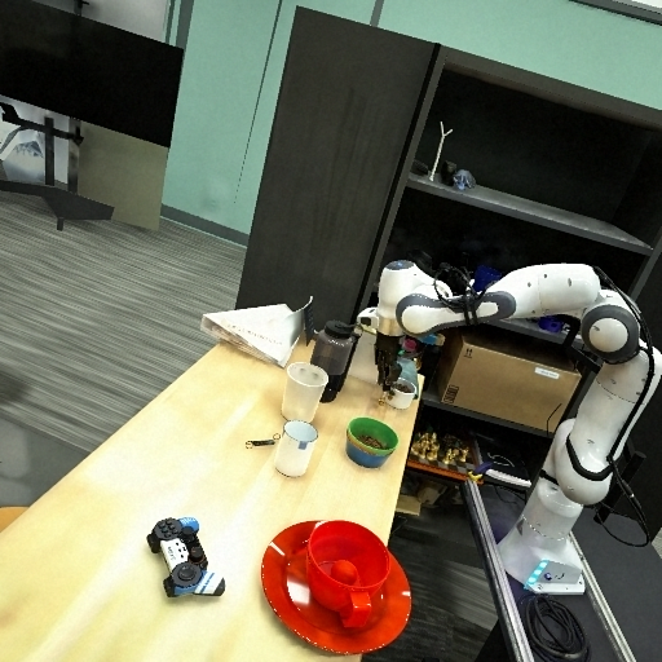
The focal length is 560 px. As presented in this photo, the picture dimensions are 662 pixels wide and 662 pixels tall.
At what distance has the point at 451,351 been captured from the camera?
2211 mm

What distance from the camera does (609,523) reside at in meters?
1.668

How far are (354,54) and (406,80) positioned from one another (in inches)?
7.23

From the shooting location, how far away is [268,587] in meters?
0.892

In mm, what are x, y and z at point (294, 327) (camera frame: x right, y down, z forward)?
(-109, -10, 1660)

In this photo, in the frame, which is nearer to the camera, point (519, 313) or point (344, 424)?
point (519, 313)

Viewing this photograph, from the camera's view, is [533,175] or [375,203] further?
[533,175]

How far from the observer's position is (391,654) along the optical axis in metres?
1.993

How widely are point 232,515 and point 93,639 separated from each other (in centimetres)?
31.3

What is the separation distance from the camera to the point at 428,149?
2210 millimetres

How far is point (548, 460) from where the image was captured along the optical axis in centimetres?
133.5

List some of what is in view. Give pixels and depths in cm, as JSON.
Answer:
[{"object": "white mug", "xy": [300, 432], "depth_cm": 120.6}, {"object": "red cup", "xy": [349, 535], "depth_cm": 98.8}, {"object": "small white bowl", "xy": [392, 397], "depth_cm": 152.8}, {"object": "white cup", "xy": [309, 378], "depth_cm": 138.9}, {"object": "game controller", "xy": [162, 537], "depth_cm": 90.4}, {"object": "paper bag", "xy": [260, 335], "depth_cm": 154.6}]

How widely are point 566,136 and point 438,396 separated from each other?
1113 mm

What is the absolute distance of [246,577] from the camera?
0.926m

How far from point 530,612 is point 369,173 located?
134.1 cm

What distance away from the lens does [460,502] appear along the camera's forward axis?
2369mm

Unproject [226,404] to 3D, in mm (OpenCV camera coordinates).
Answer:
(-248, 174, 1342)

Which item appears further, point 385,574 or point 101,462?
point 101,462
